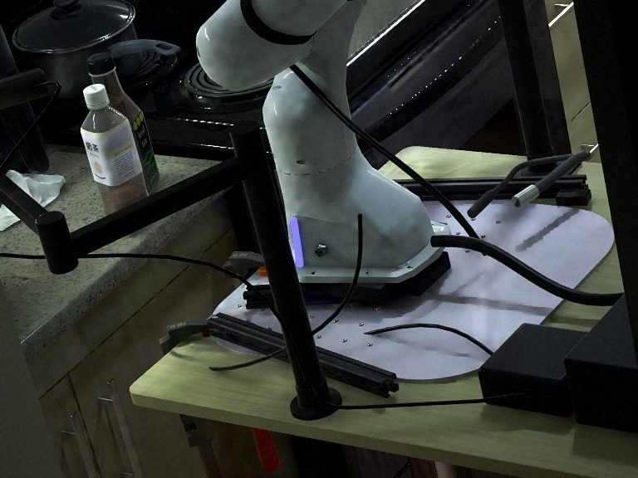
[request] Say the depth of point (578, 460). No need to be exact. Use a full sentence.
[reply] Measured from the camera, point (578, 460) is 268 centimetres away.
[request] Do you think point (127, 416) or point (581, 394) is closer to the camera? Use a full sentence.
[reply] In the depth comparison of point (127, 416) and point (581, 394), the closer one is point (581, 394).
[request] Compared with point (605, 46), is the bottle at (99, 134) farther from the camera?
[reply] Yes.
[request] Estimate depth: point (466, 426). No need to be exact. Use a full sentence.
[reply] The picture puts point (466, 426) at a depth of 280 centimetres.
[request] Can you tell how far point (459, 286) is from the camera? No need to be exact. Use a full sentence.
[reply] The z-distance from the camera to point (459, 286) is 308 centimetres.
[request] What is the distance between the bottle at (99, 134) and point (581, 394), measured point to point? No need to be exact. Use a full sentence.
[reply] In the real scene, the bottle at (99, 134) and point (581, 394) are separated by 88 centimetres, point to point.
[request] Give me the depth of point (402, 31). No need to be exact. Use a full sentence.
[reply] The depth of point (402, 31) is 364 centimetres.
